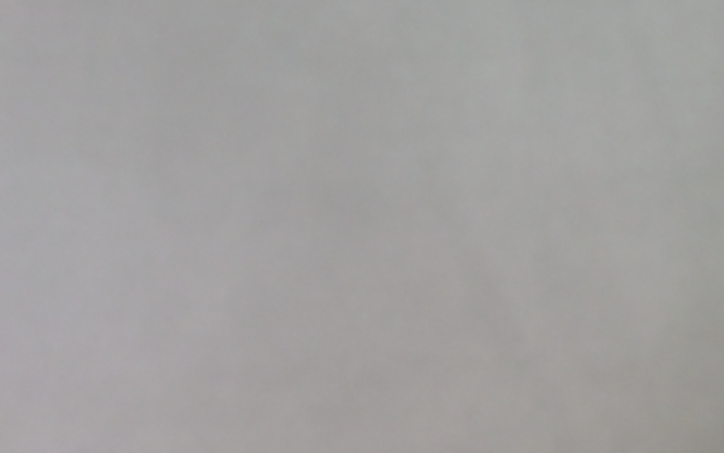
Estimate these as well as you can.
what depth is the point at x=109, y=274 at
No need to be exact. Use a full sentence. The range from the camera to the point at x=109, y=274 is 3 inches.
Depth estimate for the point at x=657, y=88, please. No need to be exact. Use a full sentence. The point at x=657, y=88 lies at roughly 3 inches from the camera.
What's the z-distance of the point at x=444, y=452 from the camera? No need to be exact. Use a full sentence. Measured from the camera, the point at x=444, y=452 is 3 inches away.
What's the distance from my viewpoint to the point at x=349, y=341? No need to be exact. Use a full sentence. Relative to the camera, the point at x=349, y=341 sits at a depth of 3 inches.
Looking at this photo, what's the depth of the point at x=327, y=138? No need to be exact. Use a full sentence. The camera's distance to the point at x=327, y=138 comes out to 3 inches.
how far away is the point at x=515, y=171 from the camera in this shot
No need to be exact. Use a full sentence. The point at x=515, y=171 is at a depth of 3 inches.
